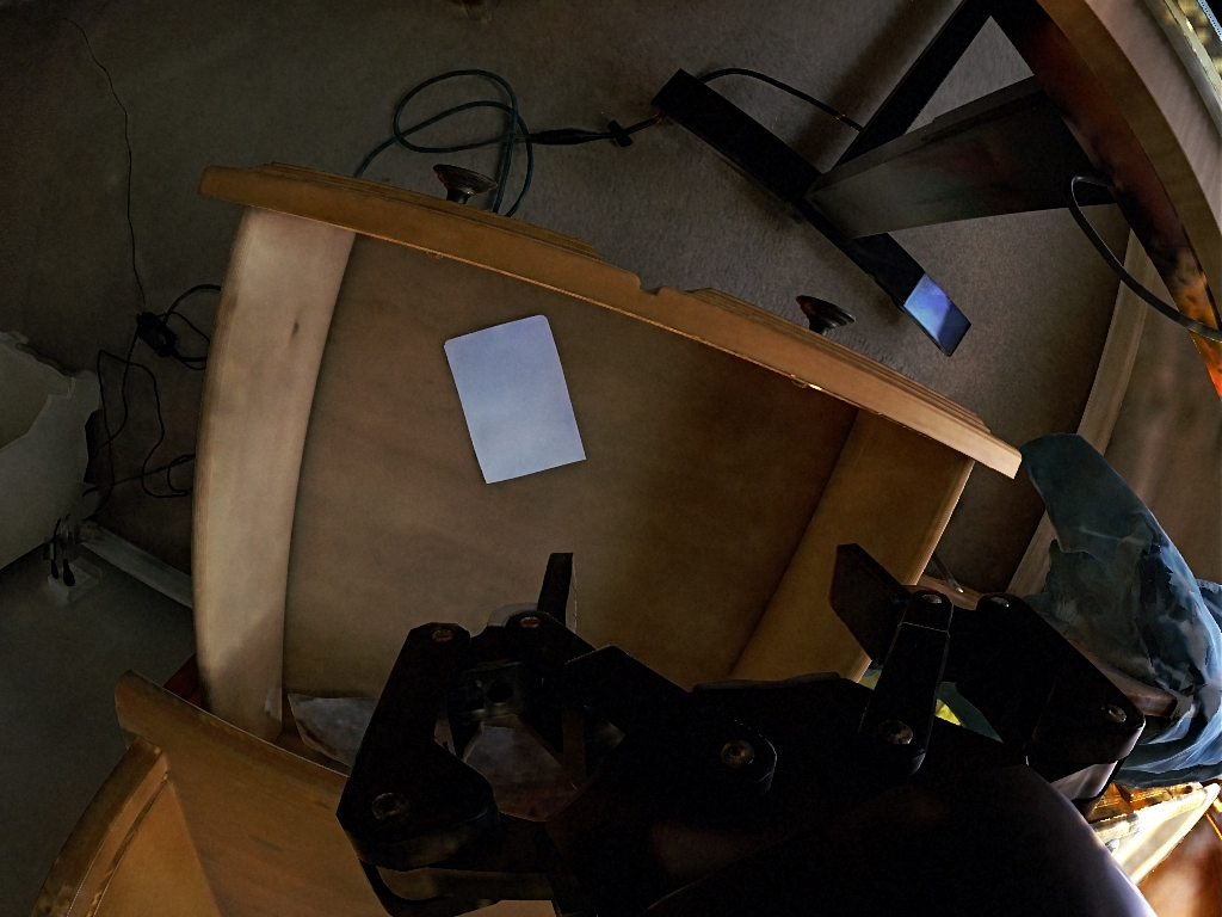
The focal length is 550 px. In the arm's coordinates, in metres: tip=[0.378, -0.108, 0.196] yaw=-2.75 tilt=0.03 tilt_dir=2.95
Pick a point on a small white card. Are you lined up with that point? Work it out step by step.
Small white card: pixel (529, 380)
Spot straight below the gripper: (653, 448)
Offset right in the image ≈ -0.070 m
Offset up in the image ≈ 0.041 m
Image right, in the arm's axes = (cos(yaw), sin(yaw)) = (cos(-2.75), sin(-2.75)) = (-0.924, -0.382)
Image up, in the arm's axes = (-sin(yaw), cos(yaw)) = (0.382, -0.924)
Move = offset right × image right + offset up × image up = -0.070 × (-0.924, -0.382) + 0.041 × (0.382, -0.924) = (0.080, -0.011) m
New position = tip + move = (0.378, -0.108) + (0.080, -0.011) = (0.458, -0.119) m
Distance to move = √(0.080² + (-0.011)²) = 0.081 m
Lined up (within 0.02 m)? 0.081 ≥ 0.02, so no
